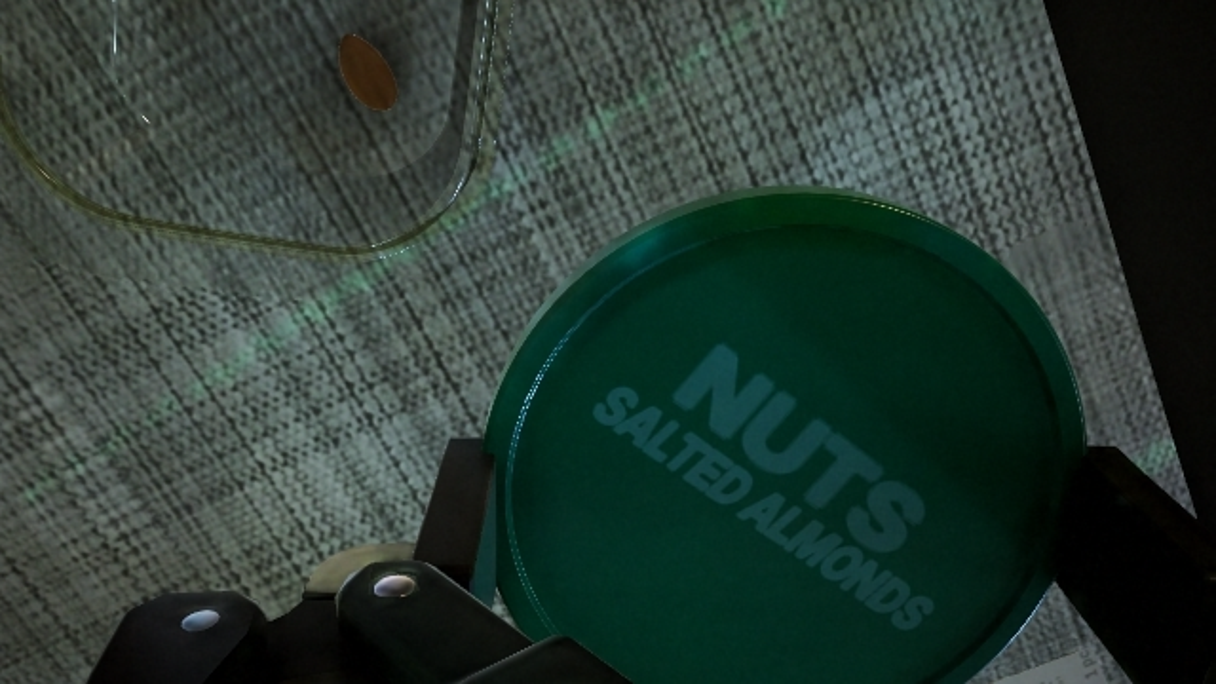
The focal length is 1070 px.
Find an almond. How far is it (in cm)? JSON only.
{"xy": [360, 71], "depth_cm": 20.9}
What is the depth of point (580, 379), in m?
0.146
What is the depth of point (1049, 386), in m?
0.149
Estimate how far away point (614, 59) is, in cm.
21.8
